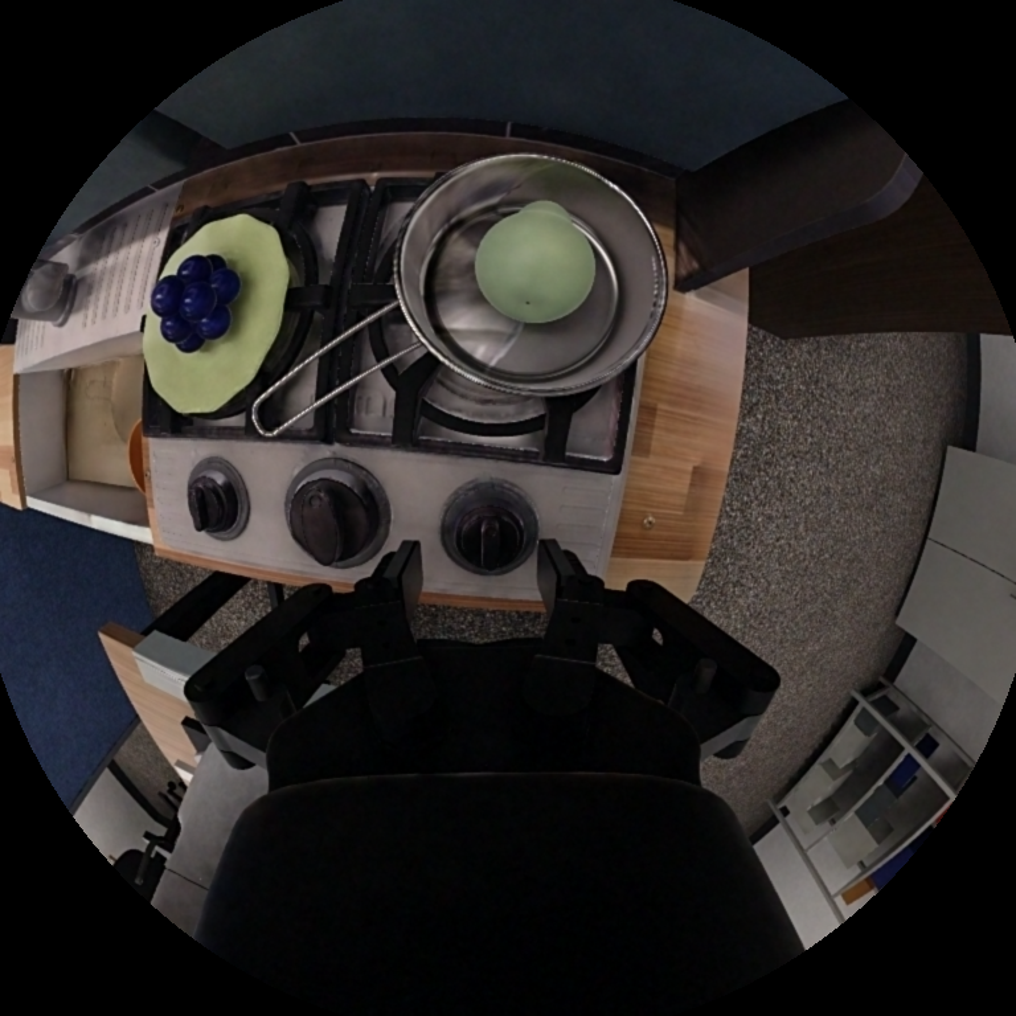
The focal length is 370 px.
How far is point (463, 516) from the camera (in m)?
0.17
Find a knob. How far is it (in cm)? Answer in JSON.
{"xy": [478, 524], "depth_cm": 16.5}
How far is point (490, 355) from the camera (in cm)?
14.0
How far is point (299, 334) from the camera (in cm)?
13.4
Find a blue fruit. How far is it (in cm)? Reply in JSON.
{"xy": [187, 318], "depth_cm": 9.5}
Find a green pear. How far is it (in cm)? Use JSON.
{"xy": [527, 287], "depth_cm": 10.0}
